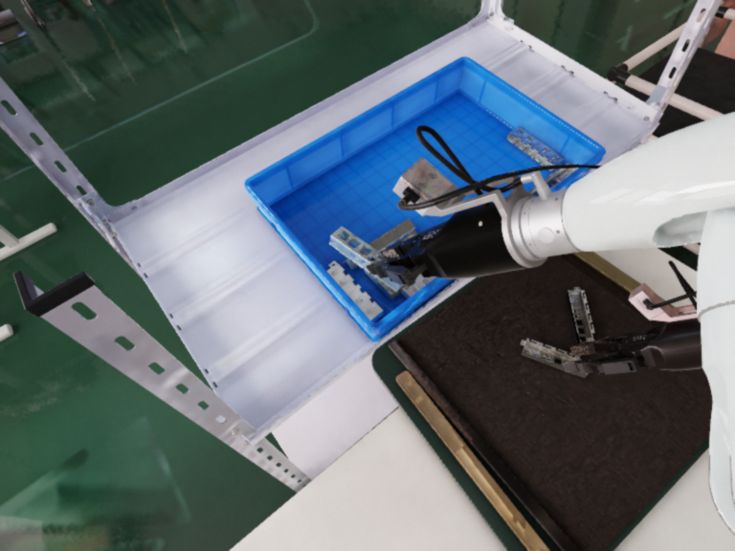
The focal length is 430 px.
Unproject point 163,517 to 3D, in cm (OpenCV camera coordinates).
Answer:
(-67.5, 80.1, 140.7)

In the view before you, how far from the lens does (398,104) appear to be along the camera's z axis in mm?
826

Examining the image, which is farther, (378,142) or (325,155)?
(378,142)

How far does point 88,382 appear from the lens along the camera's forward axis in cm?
172.3

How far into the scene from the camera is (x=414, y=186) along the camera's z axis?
454 millimetres

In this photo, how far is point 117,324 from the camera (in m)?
0.327

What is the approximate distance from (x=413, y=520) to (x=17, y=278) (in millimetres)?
732

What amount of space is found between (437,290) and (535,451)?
15.03 inches

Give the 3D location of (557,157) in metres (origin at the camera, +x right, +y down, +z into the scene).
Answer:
(0.358, -0.223, 0.804)

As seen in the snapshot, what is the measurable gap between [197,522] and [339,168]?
1263 mm

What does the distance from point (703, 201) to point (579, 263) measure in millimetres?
806

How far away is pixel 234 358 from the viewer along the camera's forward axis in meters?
0.642

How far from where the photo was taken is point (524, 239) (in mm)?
396

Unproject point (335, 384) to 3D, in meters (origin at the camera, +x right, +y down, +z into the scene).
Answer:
(-0.077, 0.260, 1.021)

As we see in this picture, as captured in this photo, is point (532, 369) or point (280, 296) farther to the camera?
point (532, 369)

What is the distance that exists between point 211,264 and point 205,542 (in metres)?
1.100

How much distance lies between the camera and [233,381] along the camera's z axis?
2.059 ft

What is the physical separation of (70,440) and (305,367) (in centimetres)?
147.4

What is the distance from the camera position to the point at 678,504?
748mm

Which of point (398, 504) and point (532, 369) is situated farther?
point (532, 369)

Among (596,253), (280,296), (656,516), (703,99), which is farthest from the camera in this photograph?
(703,99)

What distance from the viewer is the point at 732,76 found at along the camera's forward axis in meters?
1.413

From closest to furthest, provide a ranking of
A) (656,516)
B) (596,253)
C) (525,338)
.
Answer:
(656,516)
(525,338)
(596,253)
